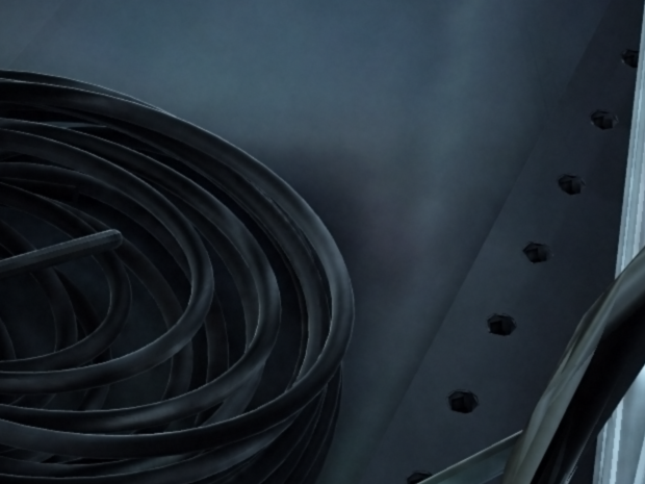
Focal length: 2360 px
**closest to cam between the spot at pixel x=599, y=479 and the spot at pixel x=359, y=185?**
the spot at pixel x=599, y=479

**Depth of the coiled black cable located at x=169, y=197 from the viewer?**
0.547 metres

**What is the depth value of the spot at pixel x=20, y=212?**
0.577 metres

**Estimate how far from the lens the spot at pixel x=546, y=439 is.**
0.370 metres

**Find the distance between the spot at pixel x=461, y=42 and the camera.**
0.629 metres

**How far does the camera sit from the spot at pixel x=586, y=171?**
0.581 metres

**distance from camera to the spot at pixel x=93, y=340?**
0.518 metres

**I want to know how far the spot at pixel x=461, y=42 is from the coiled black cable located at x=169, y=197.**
0.118 metres

